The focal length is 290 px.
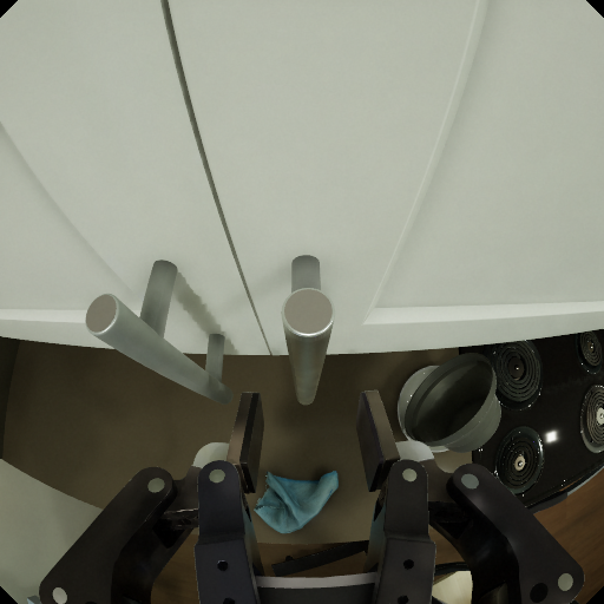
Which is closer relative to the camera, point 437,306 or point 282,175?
point 282,175

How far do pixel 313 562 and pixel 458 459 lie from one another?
1066 mm

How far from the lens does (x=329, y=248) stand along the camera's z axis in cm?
9.2

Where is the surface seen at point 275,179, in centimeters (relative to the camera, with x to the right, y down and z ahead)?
(-0.7, -3.0, 6.6)

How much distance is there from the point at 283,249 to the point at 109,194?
58mm

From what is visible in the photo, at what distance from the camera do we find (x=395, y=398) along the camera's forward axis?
0.605 meters

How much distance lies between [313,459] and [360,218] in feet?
1.939

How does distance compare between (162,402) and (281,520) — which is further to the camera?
(162,402)

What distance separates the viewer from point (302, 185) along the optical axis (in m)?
0.068

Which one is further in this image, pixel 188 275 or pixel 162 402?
pixel 162 402

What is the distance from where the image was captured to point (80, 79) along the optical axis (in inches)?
1.32

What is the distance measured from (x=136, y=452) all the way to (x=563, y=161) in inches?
31.25

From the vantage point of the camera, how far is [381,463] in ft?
0.256

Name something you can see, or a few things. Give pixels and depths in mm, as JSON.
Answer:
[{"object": "blue cloth", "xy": [287, 496], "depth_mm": 480}]

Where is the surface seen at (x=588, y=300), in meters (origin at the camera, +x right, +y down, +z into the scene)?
(0.228, -0.001, 0.146)

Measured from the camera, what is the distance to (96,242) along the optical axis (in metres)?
0.082

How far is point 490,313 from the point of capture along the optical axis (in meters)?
0.150

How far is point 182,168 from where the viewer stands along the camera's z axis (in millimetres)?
61
